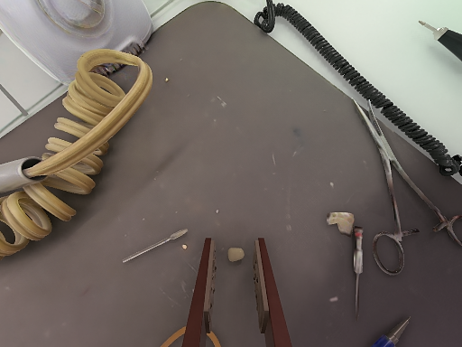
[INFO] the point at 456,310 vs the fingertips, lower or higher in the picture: lower
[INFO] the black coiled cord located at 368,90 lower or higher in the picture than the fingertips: higher
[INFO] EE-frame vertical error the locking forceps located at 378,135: up: 52 millimeters
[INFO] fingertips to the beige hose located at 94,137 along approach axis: 14 millimeters
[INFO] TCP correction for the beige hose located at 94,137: left: 72 millimeters / up: 70 millimeters
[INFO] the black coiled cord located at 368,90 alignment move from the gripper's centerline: right: 114 millimeters / up: 82 millimeters
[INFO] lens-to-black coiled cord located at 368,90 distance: 164 millimeters
